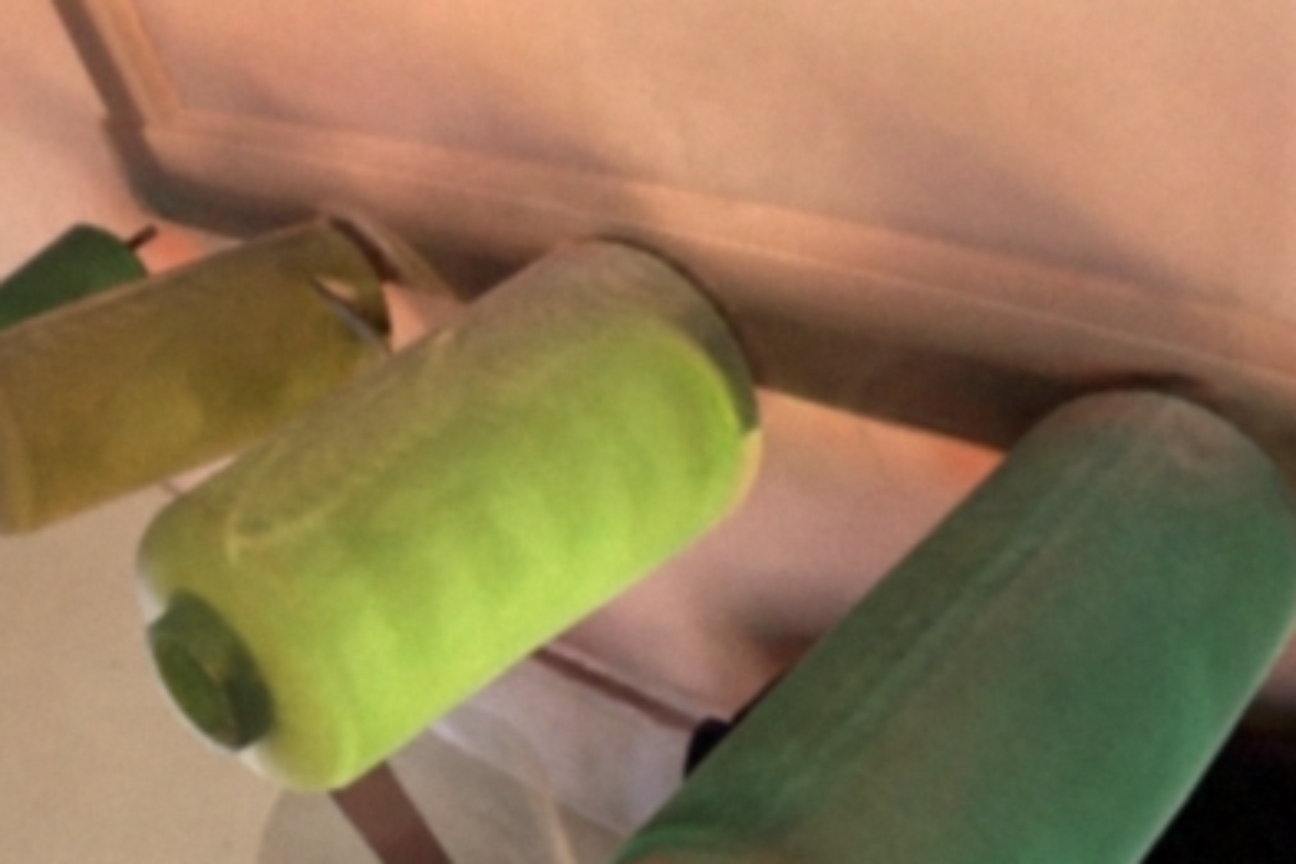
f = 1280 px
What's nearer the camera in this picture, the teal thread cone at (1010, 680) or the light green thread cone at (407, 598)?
Of the teal thread cone at (1010, 680) and the light green thread cone at (407, 598), nearest the camera position is the teal thread cone.
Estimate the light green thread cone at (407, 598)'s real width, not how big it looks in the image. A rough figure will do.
The span of the light green thread cone at (407, 598) from edge to edge is 6 centimetres.
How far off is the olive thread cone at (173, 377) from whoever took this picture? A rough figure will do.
The distance between the lens and the olive thread cone at (173, 377) is 26 centimetres.
